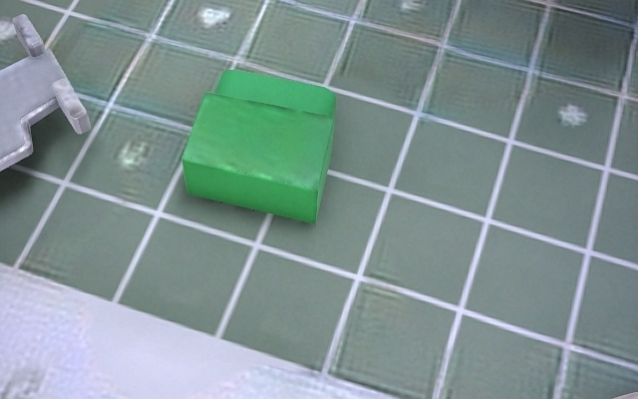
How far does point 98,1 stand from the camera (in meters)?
0.501

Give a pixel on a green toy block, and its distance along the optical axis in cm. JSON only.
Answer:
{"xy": [286, 155], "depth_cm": 41.6}

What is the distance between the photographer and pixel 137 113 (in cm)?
46.2

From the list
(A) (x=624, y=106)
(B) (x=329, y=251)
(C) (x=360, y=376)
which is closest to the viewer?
(C) (x=360, y=376)

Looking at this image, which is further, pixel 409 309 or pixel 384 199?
pixel 384 199

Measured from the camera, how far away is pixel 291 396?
1.274 ft

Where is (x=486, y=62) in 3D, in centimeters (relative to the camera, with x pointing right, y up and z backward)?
(8.7, 7.1, -48.7)

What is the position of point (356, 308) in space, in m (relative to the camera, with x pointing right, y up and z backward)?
(0.016, -0.048, -0.410)

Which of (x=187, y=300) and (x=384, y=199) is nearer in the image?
(x=187, y=300)

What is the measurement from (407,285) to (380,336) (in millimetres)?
28

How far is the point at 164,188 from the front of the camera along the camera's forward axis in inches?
17.32

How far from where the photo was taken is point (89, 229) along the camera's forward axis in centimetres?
42.7

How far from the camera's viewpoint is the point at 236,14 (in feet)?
1.638

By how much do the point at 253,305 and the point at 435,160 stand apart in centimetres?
11.6

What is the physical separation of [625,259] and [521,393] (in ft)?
0.278

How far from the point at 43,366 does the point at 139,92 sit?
14.8 cm

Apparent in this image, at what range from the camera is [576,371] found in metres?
0.398

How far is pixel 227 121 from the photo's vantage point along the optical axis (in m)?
0.425
